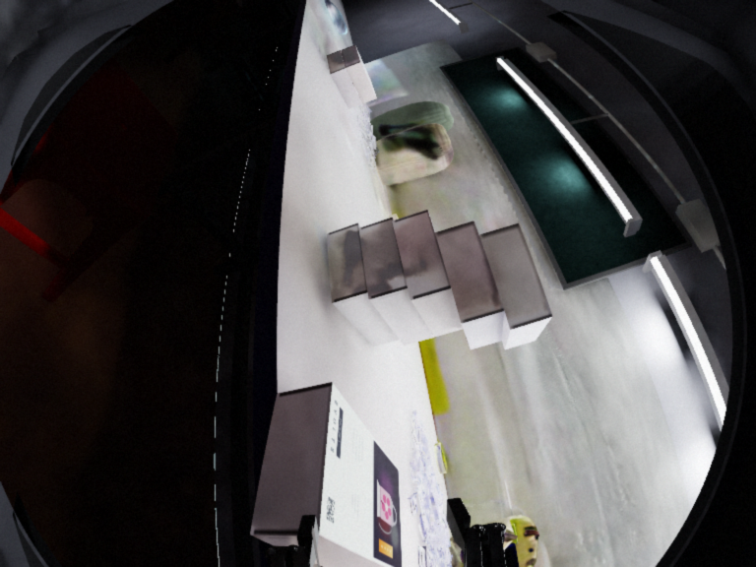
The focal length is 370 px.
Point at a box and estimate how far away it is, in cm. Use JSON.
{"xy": [470, 254], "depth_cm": 42.0}
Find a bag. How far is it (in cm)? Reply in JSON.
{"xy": [415, 146], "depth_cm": 130.8}
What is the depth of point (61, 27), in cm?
1.0
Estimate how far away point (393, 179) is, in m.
1.338
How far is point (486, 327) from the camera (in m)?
0.434
